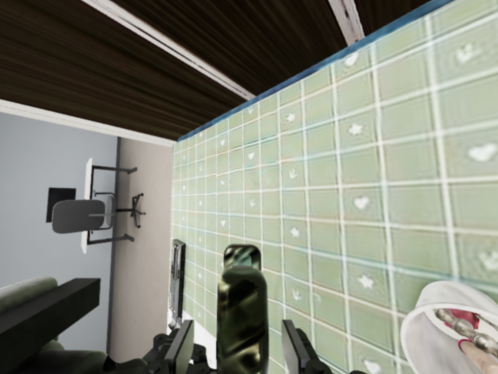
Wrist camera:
How far are the pincers' tips from the surface at (161, 343)? Give it in mm. -> 101 millimetres
I need to point straight at the surface at (322, 351). How much left/right, how much up/down? Give it in mm. -> 120 millimetres right and 112 millimetres down
The surface at (448, 184): how do the jaws need to move on all three axes to get there? Give it in mm. -> 212 millimetres right, 115 millimetres up and 34 millimetres forward
